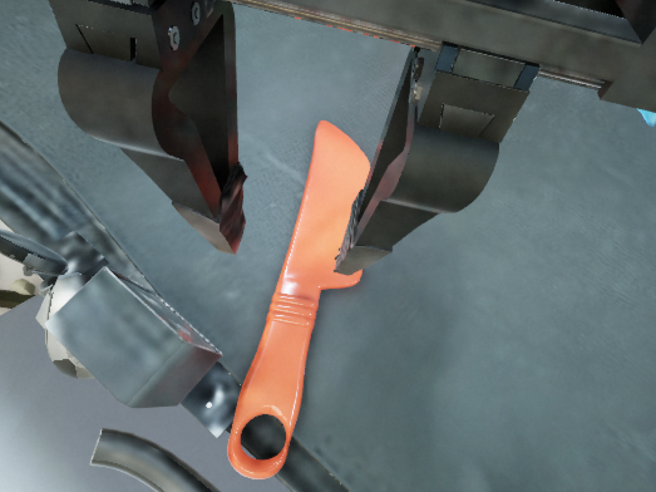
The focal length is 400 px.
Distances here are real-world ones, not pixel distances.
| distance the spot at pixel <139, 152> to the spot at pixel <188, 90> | 3.1 cm |
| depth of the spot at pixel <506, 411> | 18.0 cm |
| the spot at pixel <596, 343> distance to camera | 20.2 cm |
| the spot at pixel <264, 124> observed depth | 25.5 cm |
